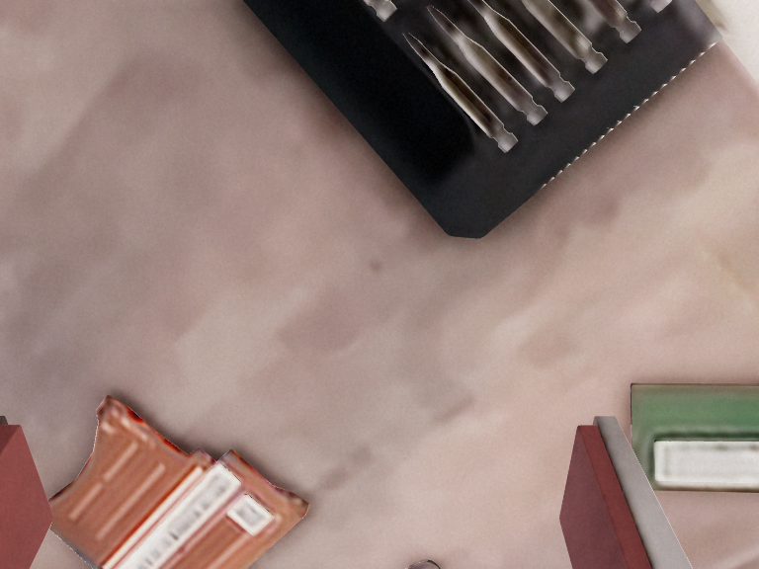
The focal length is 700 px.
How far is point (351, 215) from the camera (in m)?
0.168
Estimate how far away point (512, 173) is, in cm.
14.2
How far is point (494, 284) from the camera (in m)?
0.167
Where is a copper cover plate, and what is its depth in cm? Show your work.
Position in the image: (236, 520)
Opposite edges: (80, 472), (263, 553)
Apparent size = √((263 - 80)² + (553 - 472)²) = 200 px
Physical size ≈ 6.0 cm
Depth = focal length · physical size / apparent size = 700 · 6.0 / 200 = 21.0 cm
